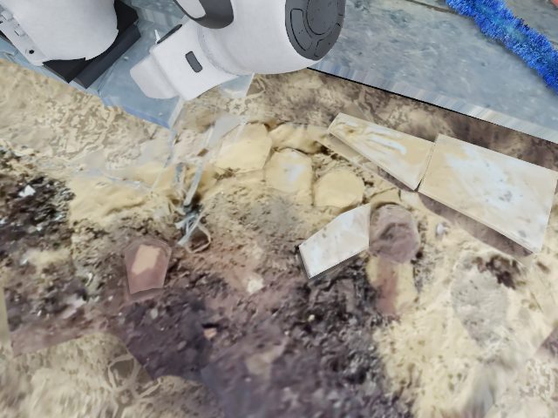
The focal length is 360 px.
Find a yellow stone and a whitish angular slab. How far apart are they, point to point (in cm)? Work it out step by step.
Yellow stone: at (337, 186), depth ≈ 67.4 cm
Whitish angular slab: at (353, 232), depth ≈ 63.7 cm
Gap across the image ≈ 8.8 cm
Depth gap = 67.4 - 63.7 = 3.7 cm
Total distance = √(gap across the image² + depth gap²) = √(8.8² + 3.7²) = 9.5 cm
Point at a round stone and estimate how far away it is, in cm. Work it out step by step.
Position in the image: (289, 173)
Opposite edges: (265, 169), (311, 169)
Span in the image = 311 - 265 = 46 px
Actual span ≈ 9.2 cm
Distance from the camera = focal length · actual span / span in the image = 360 · 9.2 / 46 = 72.0 cm
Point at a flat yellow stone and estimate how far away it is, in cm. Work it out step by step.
Position in the image: (248, 156)
Opposite edges: (224, 138), (267, 156)
Span in the image = √((267 - 224)² + (156 - 138)²) = 47 px
Actual span ≈ 9.4 cm
Distance from the camera = focal length · actual span / span in the image = 360 · 9.4 / 47 = 72.0 cm
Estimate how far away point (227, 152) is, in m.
0.699
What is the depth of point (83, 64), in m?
0.582
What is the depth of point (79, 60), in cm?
57.4
